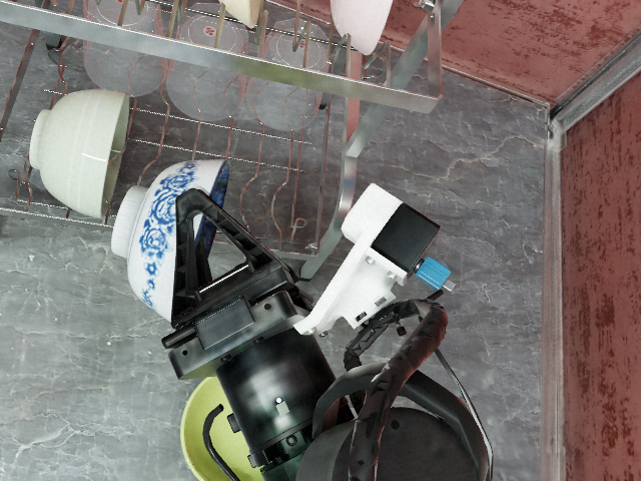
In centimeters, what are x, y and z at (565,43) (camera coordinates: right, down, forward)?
(33.4, -26.8, 73.6)

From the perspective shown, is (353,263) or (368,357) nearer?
(353,263)

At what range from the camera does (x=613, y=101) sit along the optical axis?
758 mm

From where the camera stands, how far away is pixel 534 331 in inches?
25.64

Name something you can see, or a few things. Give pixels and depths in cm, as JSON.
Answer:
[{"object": "silver dish rack", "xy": [106, 32], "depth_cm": 25.8}, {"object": "pale green bowl", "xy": [81, 179], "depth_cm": 42.9}]

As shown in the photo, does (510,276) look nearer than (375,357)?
No

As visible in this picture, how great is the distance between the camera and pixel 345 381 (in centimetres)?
22.5

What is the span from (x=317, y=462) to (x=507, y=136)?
64.8cm

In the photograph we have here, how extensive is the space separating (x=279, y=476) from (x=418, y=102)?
0.206 metres

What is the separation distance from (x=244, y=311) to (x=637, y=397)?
50.7 centimetres

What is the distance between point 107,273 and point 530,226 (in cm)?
51.9

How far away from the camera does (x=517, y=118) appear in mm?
775

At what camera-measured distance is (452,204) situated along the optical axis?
0.686 meters

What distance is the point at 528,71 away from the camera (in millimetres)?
792

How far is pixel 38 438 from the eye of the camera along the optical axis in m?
0.467

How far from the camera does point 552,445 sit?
66.0cm

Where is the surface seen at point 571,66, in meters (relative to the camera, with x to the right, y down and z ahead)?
(0.357, -0.247, 0.769)
